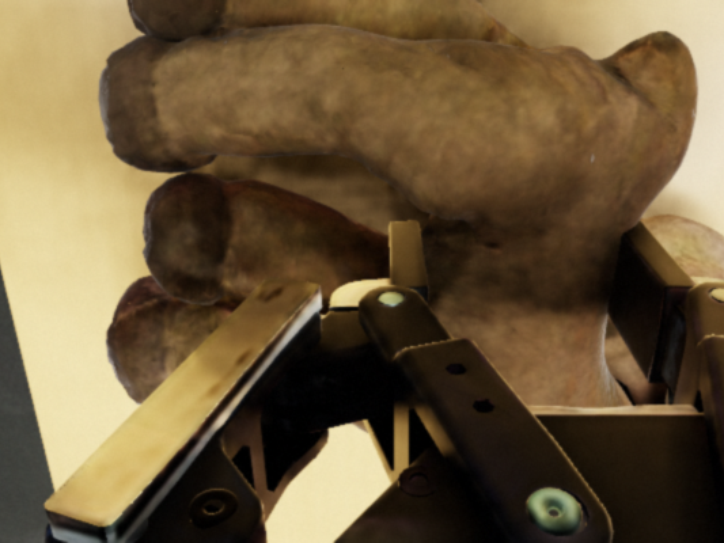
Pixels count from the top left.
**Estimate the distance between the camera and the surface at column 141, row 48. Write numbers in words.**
One hundred forty-six millimetres

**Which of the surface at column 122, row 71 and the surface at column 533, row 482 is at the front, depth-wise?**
The surface at column 533, row 482

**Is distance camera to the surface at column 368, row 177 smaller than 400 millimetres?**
Yes

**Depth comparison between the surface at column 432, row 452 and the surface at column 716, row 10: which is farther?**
The surface at column 716, row 10

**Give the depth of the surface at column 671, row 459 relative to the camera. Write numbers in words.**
Eighty-nine millimetres

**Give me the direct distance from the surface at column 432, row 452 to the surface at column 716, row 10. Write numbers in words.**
One hundred fifty-three millimetres

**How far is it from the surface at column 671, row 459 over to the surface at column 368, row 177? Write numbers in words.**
One hundred twenty-seven millimetres

